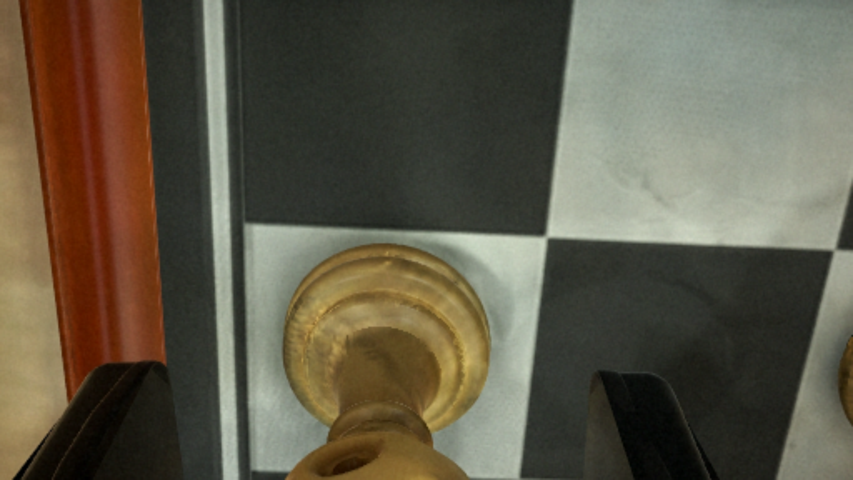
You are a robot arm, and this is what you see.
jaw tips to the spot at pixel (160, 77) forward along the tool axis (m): 0.036
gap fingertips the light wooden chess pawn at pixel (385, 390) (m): 0.014
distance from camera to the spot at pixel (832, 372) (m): 0.123
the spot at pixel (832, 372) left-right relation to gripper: right
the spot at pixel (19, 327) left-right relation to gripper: left
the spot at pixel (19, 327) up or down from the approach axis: down
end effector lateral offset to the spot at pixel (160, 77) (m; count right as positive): -0.029
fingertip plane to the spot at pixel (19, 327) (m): 0.056
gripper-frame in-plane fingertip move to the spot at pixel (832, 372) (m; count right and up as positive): 0.063, -0.013
